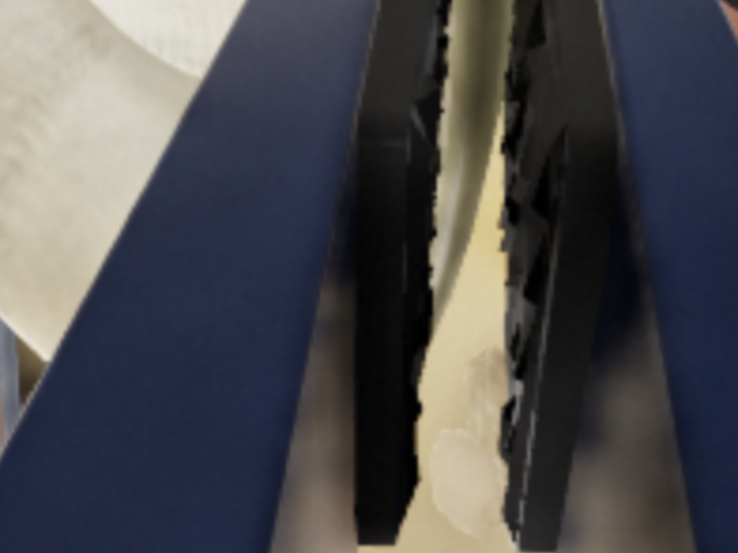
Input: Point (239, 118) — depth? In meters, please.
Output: Approximately 0.041 meters.
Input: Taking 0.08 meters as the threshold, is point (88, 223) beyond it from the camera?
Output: Yes
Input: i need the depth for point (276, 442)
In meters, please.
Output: Around 0.029 meters.
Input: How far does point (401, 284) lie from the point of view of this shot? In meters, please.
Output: Close to 0.047 meters.
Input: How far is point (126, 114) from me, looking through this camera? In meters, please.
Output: Looks like 0.175 meters.
